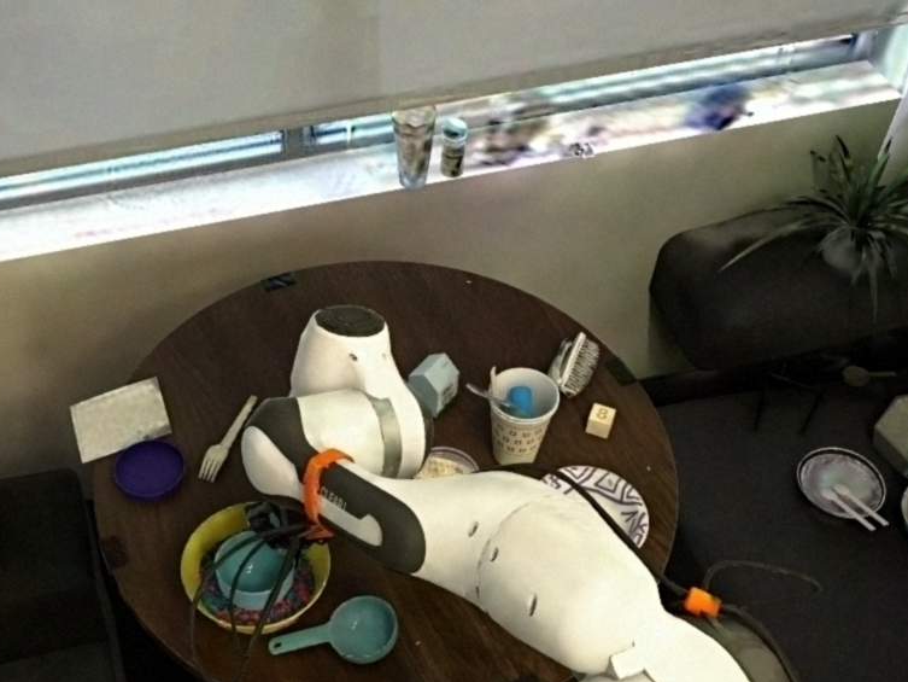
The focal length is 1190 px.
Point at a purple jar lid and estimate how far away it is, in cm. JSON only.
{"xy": [157, 462], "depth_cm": 158.0}
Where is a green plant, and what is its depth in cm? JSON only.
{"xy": [851, 237], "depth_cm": 238.0}
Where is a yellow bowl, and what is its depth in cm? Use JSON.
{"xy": [236, 514], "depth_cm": 145.8}
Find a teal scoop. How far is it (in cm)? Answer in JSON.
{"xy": [355, 628], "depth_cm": 141.3}
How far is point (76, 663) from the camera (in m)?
2.17
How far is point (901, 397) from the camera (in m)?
2.50
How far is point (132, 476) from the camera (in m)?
1.57
